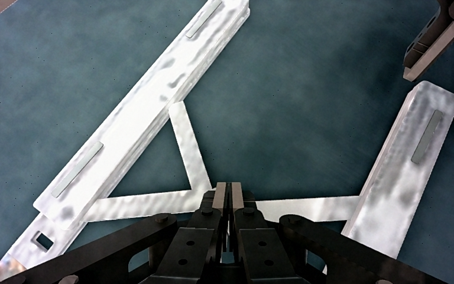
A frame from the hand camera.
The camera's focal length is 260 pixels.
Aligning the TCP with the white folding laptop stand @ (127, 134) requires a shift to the left.
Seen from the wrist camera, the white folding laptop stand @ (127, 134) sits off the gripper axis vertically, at 3.4 cm up.
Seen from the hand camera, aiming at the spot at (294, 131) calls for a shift up.
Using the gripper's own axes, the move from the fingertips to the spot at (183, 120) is 3.3 cm left, 4.2 cm up and 4.7 cm forward.
